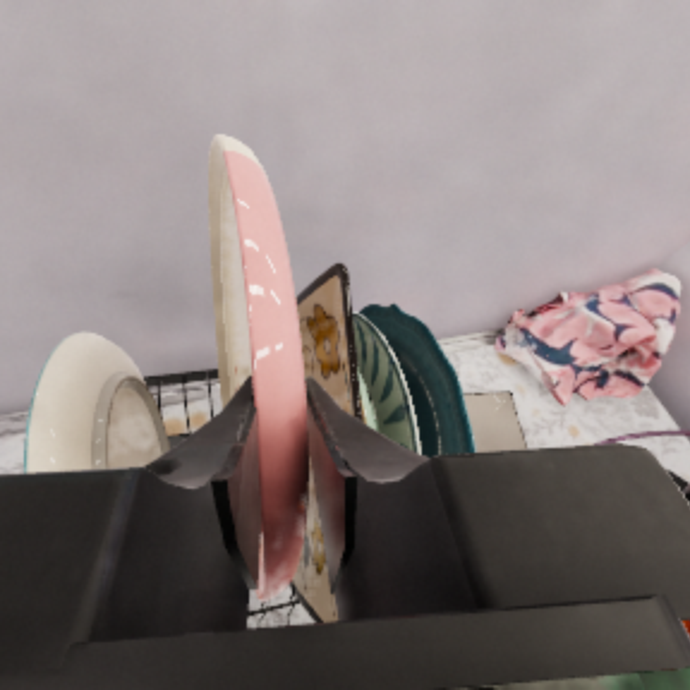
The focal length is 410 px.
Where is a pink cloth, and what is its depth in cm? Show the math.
Position in the image: (588, 346)
Edges: (581, 292), (608, 397)
Size in the image = sqrt((608 - 581)^2 + (397 - 292)^2) = 108 px
Actual size: about 19.3 cm
Depth = focal length * actual size / size in the image = 410 * 19.3 / 108 = 73.3 cm
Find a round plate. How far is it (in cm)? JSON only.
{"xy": [267, 358], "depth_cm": 11.1}
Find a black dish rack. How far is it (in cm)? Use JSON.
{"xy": [168, 377], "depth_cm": 39.1}
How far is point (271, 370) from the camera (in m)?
0.111
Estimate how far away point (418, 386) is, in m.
0.303
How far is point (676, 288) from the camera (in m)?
0.729
